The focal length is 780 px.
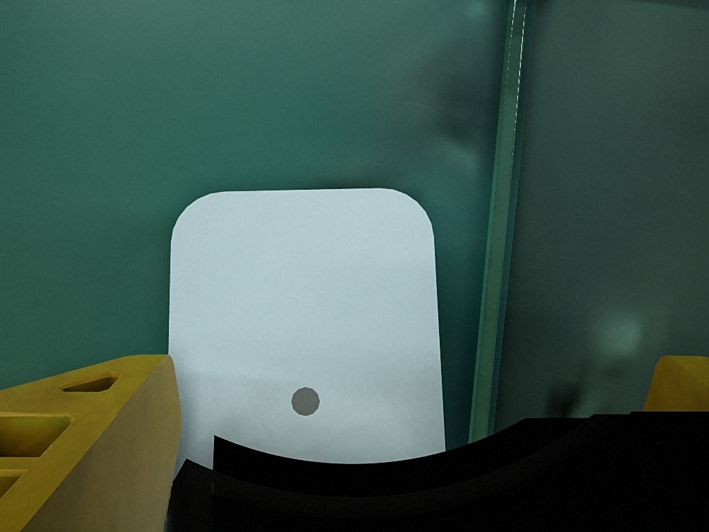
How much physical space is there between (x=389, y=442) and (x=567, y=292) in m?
0.061

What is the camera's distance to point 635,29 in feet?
0.515

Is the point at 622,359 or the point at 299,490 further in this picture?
the point at 622,359

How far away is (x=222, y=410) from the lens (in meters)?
0.120

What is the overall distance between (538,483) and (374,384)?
10.5 cm

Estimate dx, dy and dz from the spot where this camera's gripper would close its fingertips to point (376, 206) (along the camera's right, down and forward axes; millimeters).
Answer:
(-4, -26, 21)

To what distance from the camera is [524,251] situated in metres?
0.161

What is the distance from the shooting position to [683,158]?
160 millimetres

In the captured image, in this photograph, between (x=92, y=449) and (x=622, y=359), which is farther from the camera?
(x=622, y=359)

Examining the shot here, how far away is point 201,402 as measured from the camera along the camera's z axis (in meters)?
0.120

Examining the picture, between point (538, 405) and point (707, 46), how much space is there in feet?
0.264

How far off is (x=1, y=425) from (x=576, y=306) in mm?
115

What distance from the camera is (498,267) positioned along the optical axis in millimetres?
156

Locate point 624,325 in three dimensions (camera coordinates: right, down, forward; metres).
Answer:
(0.056, 0.012, 0.163)

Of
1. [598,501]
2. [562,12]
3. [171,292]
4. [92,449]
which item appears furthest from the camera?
[562,12]

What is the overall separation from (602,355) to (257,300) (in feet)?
0.259

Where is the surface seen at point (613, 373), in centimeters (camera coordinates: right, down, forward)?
(5.4, 2.2, 16.4)

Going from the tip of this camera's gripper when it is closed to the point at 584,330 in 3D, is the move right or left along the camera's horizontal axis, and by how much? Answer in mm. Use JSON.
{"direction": "right", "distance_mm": 40}

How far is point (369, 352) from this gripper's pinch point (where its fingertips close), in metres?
0.017

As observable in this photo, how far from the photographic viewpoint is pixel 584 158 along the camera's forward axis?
0.159 metres

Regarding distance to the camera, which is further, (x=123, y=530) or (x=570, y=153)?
(x=570, y=153)

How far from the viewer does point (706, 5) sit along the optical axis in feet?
0.515

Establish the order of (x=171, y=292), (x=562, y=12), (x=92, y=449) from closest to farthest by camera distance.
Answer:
(x=92, y=449) < (x=171, y=292) < (x=562, y=12)

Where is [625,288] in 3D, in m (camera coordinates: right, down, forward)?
(0.056, 0.005, 0.162)

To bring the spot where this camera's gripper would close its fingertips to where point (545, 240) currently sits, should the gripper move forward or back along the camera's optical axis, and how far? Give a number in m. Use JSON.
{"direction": "forward", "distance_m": 0.054}

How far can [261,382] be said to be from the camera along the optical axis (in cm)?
12.1

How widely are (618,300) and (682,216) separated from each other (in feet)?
0.071
